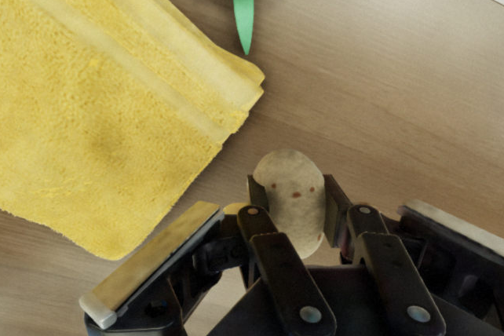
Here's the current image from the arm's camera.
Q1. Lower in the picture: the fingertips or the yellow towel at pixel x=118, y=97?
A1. The fingertips.

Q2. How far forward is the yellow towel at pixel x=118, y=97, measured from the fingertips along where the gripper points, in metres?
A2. 0.051 metres.

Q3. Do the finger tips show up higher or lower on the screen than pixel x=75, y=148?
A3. Lower.

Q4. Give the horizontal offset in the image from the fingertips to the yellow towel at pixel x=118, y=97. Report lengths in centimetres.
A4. Left by 9.7 centimetres.

